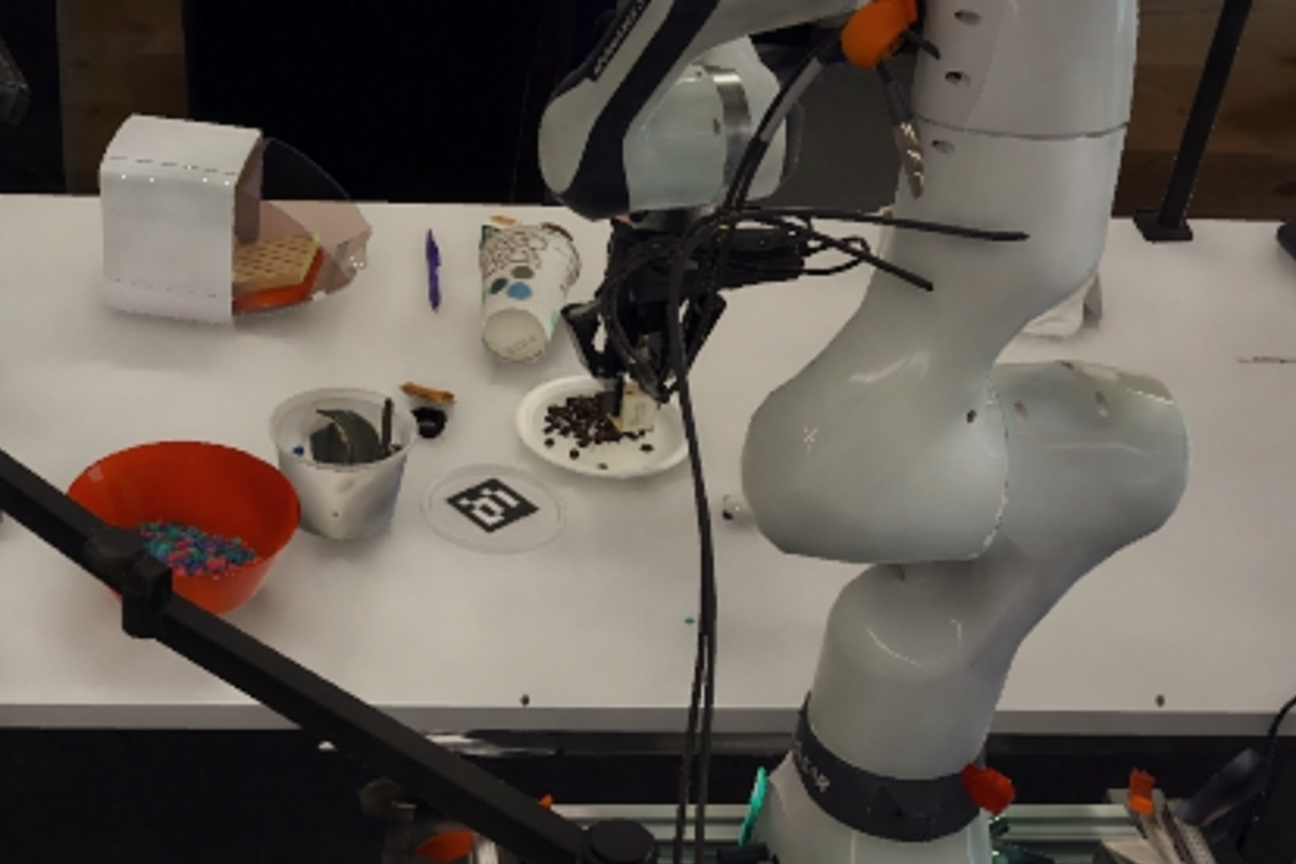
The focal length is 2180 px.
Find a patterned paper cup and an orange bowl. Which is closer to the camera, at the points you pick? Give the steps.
Patterned paper cup: at (533, 280), depth ≈ 190.4 cm
Orange bowl: at (264, 502), depth ≈ 167.5 cm
Comparison: 167.5 < 190.4
Closer to the camera: orange bowl
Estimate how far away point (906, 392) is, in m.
1.16
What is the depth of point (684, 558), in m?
1.72
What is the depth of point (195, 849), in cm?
255.2
